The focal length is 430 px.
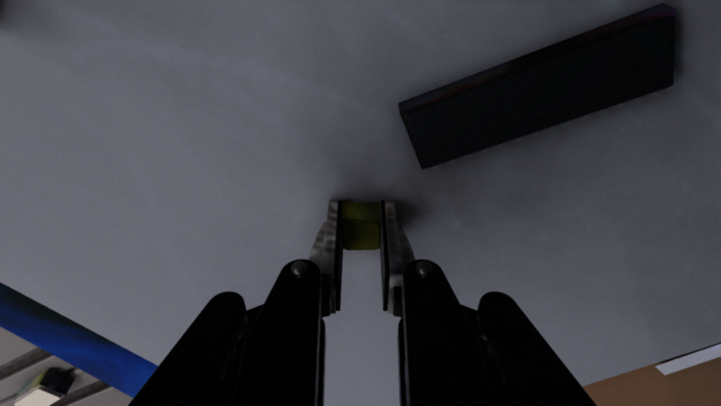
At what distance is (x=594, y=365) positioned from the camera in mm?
236

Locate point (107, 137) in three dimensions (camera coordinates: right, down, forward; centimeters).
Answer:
(-8.7, -2.3, 14.8)

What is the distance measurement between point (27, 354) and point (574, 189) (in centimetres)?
31.6

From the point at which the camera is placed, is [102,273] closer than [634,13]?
No

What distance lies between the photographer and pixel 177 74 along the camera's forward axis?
134 mm

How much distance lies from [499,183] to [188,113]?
0.370 ft

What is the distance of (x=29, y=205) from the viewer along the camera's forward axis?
16.6 cm

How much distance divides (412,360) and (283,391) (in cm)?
3.1

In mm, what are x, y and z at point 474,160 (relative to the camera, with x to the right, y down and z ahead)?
(41, -15, 154)

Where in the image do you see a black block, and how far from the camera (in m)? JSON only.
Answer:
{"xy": [588, 88], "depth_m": 0.128}

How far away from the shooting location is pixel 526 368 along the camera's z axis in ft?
0.338

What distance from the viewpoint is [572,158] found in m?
0.153

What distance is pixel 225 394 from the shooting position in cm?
11.7

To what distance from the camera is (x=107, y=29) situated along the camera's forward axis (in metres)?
0.126

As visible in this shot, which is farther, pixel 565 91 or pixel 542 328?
pixel 542 328

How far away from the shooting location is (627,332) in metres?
0.217

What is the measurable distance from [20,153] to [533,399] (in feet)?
0.588
